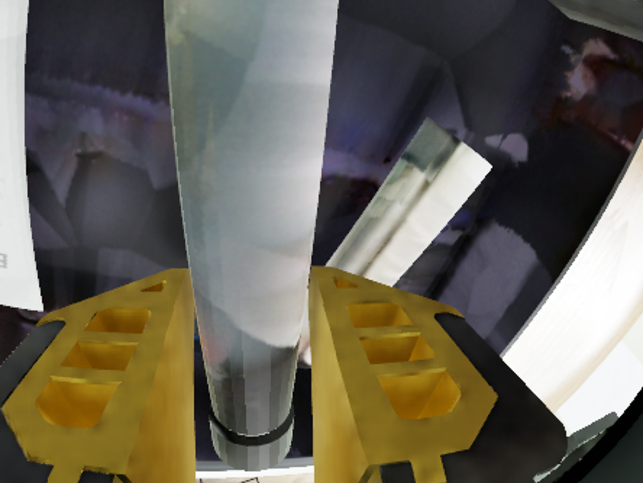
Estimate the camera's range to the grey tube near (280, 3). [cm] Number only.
6.2
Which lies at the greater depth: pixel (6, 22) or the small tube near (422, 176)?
small tube near (422, 176)
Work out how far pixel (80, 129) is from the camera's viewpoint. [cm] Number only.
10.7
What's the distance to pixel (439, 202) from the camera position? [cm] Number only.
13.4
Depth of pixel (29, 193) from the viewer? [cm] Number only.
11.2
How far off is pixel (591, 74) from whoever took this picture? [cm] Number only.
12.8
